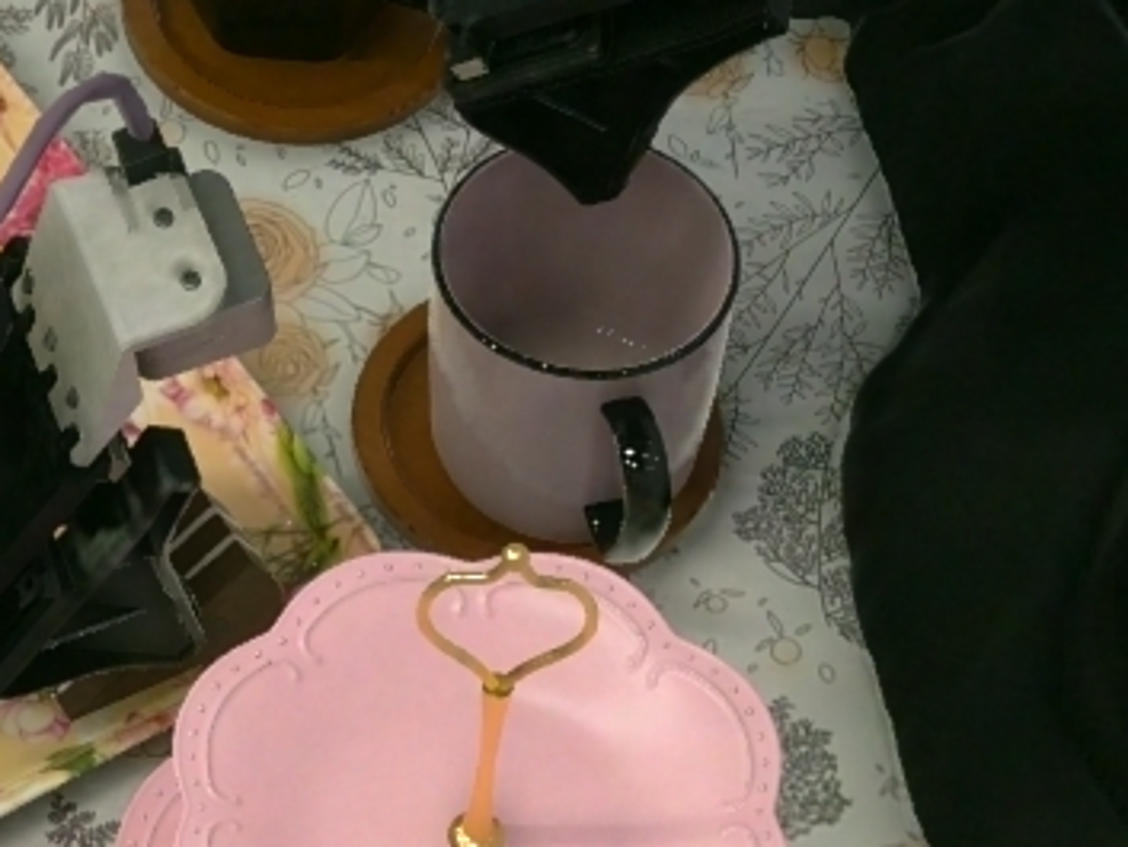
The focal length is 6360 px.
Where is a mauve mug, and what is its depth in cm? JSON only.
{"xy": [599, 292], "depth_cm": 190.6}
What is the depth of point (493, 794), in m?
1.60
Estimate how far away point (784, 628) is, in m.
1.88
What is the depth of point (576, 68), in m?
1.75
